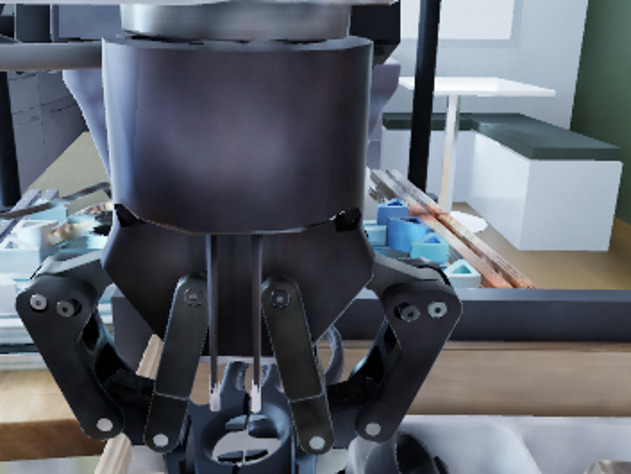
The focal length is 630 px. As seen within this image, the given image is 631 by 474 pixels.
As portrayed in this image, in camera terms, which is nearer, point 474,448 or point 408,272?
point 408,272

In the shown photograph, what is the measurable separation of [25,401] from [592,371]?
1.232 ft

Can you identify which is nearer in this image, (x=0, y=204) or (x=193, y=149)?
(x=193, y=149)

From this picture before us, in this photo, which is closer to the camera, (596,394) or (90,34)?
(90,34)

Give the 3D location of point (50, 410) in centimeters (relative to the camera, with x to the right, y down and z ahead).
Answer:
(-18.6, 12.2, 43.4)

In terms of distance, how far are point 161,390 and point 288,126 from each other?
0.319ft

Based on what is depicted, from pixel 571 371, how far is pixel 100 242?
490 millimetres

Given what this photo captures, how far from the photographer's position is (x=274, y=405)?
0.27 meters

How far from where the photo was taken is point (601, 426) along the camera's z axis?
37.3 cm

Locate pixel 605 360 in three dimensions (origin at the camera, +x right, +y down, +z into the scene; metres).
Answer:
(0.167, 0.071, 0.378)

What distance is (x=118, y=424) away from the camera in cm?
20.4

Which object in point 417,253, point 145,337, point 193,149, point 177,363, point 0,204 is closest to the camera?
point 193,149

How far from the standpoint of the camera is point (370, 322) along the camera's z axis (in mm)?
375

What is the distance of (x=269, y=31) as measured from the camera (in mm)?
146

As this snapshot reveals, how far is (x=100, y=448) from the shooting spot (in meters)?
0.44

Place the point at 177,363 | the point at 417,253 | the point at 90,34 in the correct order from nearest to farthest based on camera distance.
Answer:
the point at 177,363 → the point at 90,34 → the point at 417,253

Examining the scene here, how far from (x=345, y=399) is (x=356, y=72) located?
0.369 feet

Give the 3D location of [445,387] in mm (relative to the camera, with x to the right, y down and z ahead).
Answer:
(76, 88, 378)

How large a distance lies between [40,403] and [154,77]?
14.59 inches

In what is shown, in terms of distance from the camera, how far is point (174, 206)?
157mm

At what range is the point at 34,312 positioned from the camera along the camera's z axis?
0.19 metres

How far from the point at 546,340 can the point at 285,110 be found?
0.956ft

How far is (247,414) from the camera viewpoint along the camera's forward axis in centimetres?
27.8
